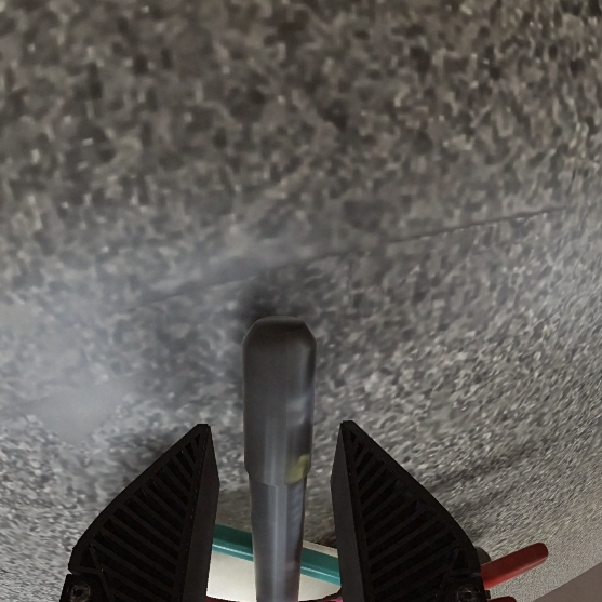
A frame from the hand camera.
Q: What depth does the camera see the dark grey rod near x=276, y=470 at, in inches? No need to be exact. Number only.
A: 4
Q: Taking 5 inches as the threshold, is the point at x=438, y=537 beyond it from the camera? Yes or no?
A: no
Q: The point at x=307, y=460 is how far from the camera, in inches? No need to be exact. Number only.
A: 4
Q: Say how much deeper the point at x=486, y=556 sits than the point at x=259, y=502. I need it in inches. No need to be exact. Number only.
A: 4
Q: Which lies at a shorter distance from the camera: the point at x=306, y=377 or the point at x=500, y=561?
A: point at x=306, y=377
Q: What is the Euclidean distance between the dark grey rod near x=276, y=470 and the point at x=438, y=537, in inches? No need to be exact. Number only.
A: 2
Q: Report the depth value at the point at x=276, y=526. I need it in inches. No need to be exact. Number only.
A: 4
